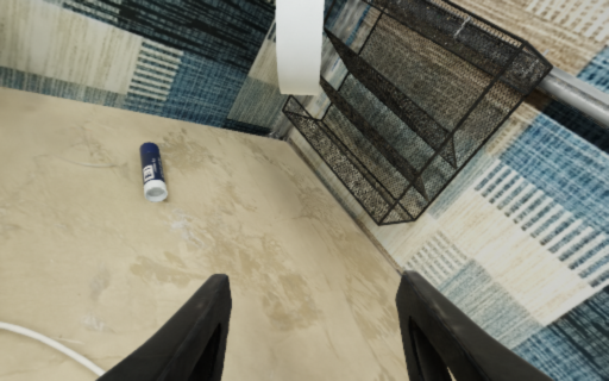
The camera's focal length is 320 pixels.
Find how much the white shoelace at pixel (70, 354) is above or below the end effector axis, per the wrist camera.
a) 5.6 inches up b) 5.6 inches down
-> b
State the gripper-frame displacement from the fingertips to pixel (249, 301).
a) 2.5 inches left; 8.2 inches up; 6.8 inches forward b) 2.5 inches right; 8.2 inches down; 6.8 inches forward c) 2.5 inches right; 8.2 inches up; 6.8 inches forward d) 2.5 inches left; 8.2 inches down; 6.8 inches forward
-> d
distance from fingertips to pixel (217, 211)?
a) 50.0 inches b) 33.0 inches c) 21.8 inches d) 14.4 inches
-> d
